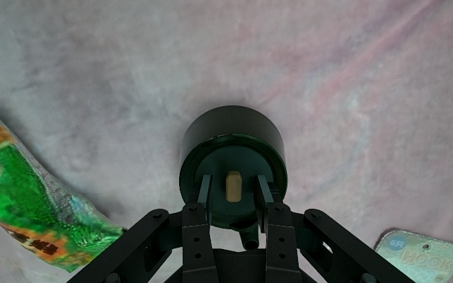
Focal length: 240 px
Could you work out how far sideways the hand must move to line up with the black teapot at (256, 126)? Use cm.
Right 1.7 cm.
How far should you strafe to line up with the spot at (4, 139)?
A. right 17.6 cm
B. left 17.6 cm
B. left 17.6 cm
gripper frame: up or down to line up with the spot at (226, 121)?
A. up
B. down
A. up
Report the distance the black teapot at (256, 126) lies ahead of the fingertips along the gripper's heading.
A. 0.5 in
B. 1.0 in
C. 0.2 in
B. 1.0 in
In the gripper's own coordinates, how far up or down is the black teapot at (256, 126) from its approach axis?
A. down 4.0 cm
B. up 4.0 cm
B. up 4.0 cm
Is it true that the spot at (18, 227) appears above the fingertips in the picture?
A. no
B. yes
A. no
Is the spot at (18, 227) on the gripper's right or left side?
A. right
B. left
B. left
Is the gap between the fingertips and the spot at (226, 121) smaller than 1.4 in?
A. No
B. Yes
A. No
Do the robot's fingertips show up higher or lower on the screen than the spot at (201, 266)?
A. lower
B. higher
B. higher
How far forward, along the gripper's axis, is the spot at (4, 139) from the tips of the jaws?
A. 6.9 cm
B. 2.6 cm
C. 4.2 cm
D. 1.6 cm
B. 2.6 cm
